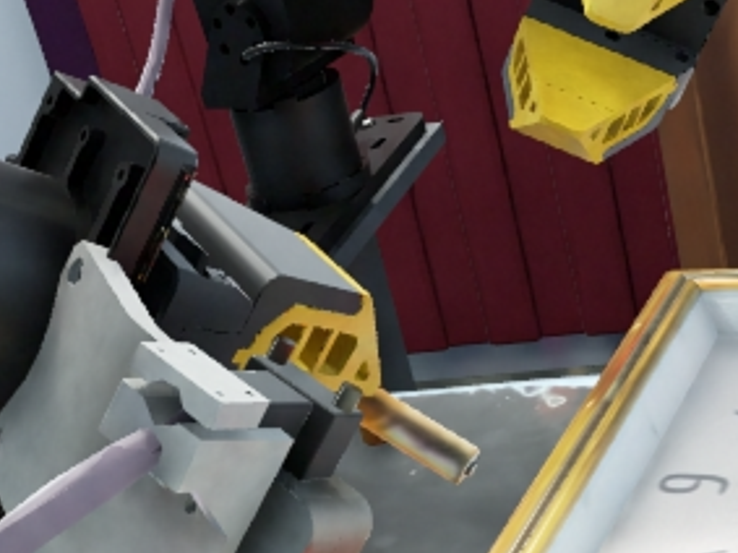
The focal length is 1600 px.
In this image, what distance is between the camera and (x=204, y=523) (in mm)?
282

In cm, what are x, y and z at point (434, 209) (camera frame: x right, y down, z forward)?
(8.9, -9.1, 226.8)

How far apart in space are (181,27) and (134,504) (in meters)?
1.993

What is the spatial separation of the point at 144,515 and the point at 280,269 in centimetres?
7.4

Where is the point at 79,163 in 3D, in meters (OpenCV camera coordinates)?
(-0.061, -0.024, 0.336)

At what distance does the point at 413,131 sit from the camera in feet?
3.078

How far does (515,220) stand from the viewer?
88.18 inches

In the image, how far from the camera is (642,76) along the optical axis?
1.918 feet

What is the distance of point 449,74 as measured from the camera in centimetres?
216.3

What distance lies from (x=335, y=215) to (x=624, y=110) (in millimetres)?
297

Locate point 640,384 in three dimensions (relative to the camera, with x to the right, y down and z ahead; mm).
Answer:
(96, 39, 585)

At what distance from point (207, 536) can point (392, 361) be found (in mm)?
648

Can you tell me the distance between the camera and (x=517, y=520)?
1.719 ft

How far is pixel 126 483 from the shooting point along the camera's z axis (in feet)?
0.830

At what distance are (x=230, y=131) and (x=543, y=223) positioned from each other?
45.6 cm

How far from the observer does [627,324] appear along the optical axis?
7.439 feet

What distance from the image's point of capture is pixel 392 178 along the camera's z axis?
901 millimetres
